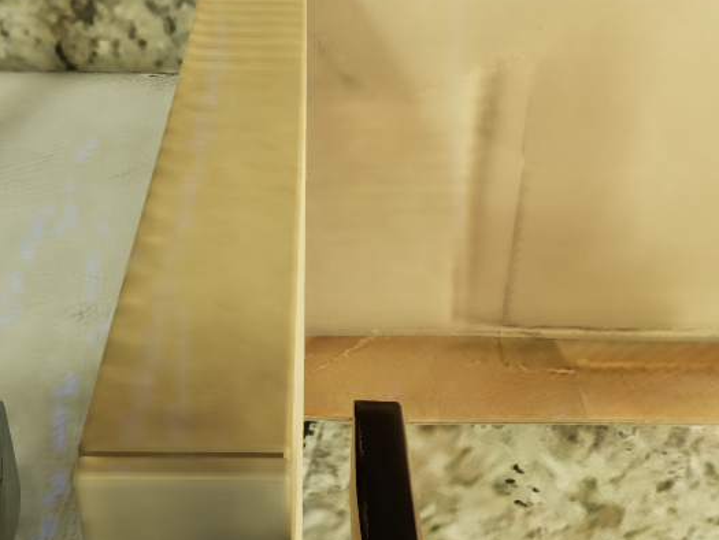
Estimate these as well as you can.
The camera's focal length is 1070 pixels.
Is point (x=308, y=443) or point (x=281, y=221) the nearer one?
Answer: point (x=281, y=221)
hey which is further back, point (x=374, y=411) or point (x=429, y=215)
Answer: point (x=429, y=215)
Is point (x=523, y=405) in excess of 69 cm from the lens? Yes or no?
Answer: No.
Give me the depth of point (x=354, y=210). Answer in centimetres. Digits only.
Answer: 37.8
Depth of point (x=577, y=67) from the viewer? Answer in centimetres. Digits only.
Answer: 35.1
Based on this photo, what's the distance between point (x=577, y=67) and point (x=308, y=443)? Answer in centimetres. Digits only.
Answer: 19.1
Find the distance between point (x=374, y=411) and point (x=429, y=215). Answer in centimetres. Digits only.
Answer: 24.0
